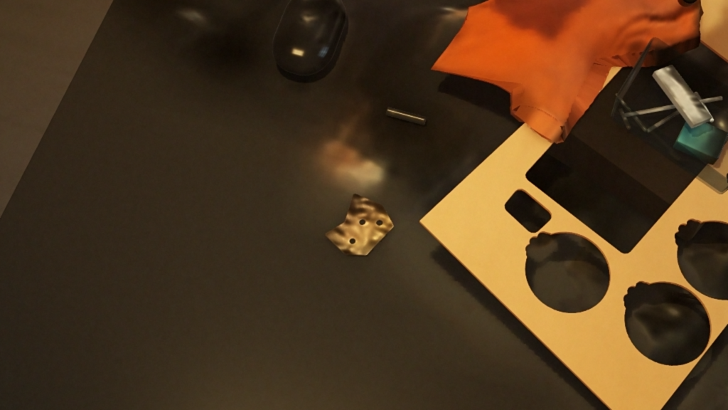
Q: How far into the scene is the wooden board at 467,233, counting from the camera (inches)?
A: approximately 34.6 inches
Q: Kindly provide the distance between the black mouse at 302,21 and the wooden board at 467,233. Report lengths in inches.
A: approximately 11.3 inches
Q: What distance is point 288,50 from the camera at (inches)?
A: approximately 39.6 inches
Q: Let me know the depth of the black mouse at 302,21. Report lengths in inches.
A: approximately 40.1 inches
Q: Can you tell me whether point 641,367 or point 301,56 is closer to the camera?
A: point 641,367
Q: Roughly how far is point 479,277 from point 641,367 in the actual scene (inches)?
A: approximately 5.8 inches
Q: Using depth, how far is point 698,214 from point 650,110 (inches)?
A: approximately 4.0 inches
Q: need distance point 521,176 to point 301,56
Report lengths in inches.
A: approximately 9.8 inches
